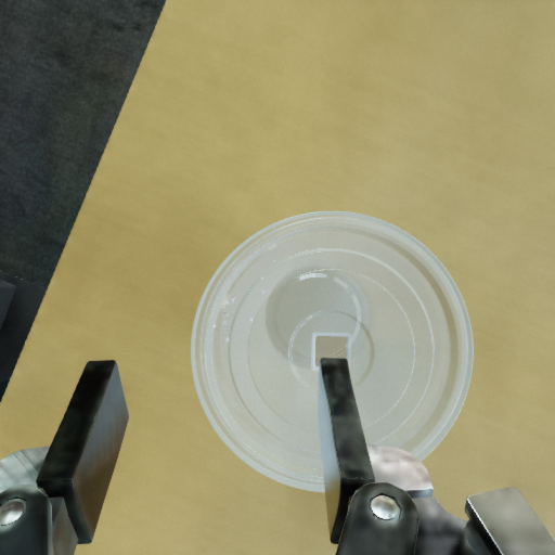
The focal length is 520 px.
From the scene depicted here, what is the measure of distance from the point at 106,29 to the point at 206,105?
0.882 metres

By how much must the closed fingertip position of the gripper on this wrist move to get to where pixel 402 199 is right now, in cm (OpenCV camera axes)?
(8.6, -7.1, 16.0)

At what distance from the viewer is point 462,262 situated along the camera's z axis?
0.979 feet

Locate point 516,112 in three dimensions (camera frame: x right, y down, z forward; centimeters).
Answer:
(13.5, -9.4, 29.5)

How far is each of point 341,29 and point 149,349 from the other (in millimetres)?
215

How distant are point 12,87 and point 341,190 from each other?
0.990 metres

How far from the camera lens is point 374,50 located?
11.67 inches

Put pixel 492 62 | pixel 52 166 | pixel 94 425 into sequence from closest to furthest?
pixel 94 425
pixel 492 62
pixel 52 166

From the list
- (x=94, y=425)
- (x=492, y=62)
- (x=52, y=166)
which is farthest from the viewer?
(x=52, y=166)

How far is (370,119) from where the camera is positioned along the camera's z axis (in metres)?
0.298

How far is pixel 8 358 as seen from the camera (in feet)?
3.331

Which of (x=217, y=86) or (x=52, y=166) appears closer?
(x=217, y=86)

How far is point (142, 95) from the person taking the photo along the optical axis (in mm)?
301

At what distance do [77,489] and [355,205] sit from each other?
22.8 cm

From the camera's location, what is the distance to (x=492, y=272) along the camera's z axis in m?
0.298

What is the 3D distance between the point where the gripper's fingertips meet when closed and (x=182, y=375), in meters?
0.174

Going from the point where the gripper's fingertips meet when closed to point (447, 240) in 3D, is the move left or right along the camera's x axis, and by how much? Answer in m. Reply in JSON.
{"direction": "right", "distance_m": 0.111}

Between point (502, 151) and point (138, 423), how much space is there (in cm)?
26.2

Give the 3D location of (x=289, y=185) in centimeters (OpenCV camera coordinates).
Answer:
(0.7, -5.3, 30.0)

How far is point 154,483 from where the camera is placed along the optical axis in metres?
0.307

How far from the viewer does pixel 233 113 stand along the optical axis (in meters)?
0.300

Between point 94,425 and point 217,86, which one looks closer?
point 94,425

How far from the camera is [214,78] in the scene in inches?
11.78

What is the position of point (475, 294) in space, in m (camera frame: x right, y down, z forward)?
(0.113, 0.010, 0.299)

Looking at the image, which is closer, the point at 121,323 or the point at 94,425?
the point at 94,425

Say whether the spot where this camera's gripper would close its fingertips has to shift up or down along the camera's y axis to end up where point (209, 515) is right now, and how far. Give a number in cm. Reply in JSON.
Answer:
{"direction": "down", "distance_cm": 11.3}

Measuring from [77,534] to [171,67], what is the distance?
0.259 meters
